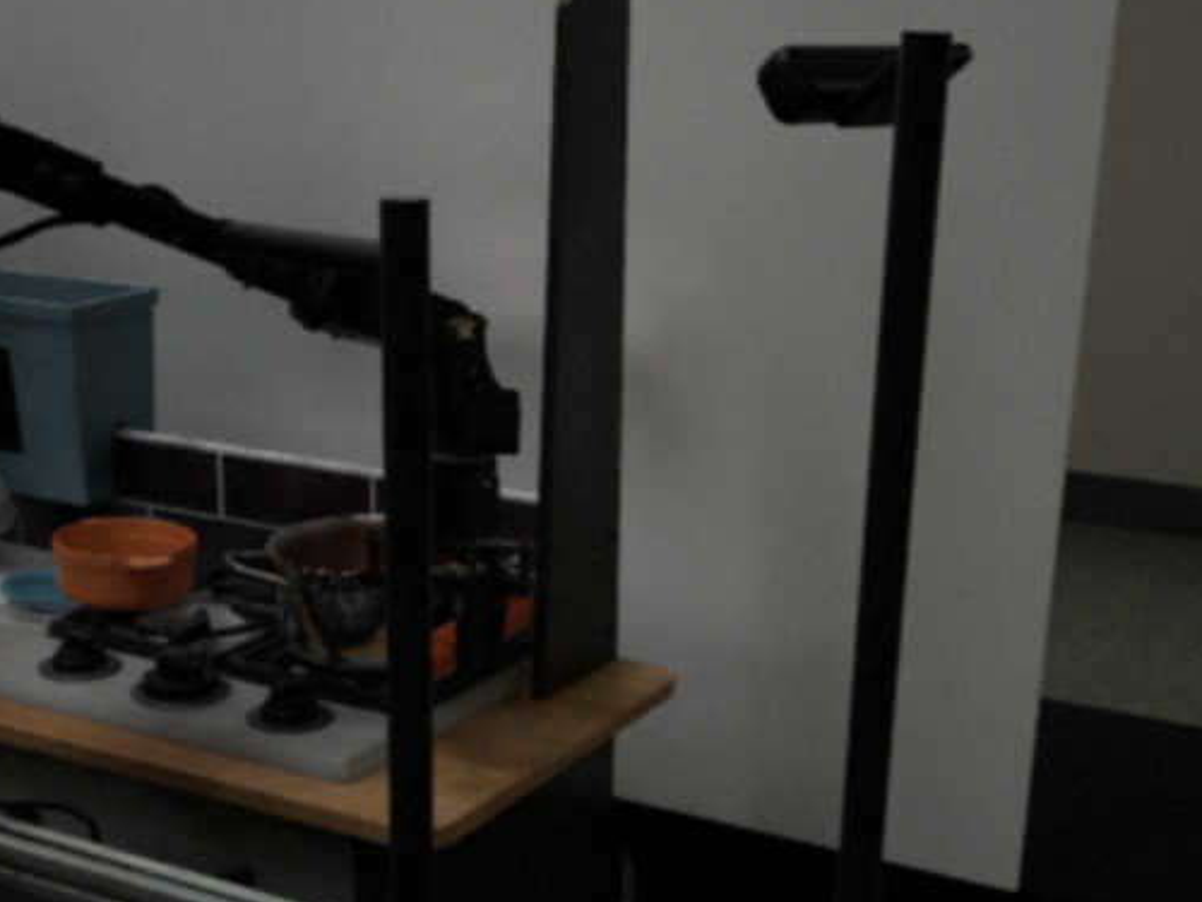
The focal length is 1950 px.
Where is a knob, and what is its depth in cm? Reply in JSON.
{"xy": [169, 674], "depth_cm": 114.0}
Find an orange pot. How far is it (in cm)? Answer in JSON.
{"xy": [102, 576], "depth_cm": 121.1}
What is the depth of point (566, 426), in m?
1.14
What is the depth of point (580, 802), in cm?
125.3
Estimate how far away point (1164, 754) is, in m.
1.62
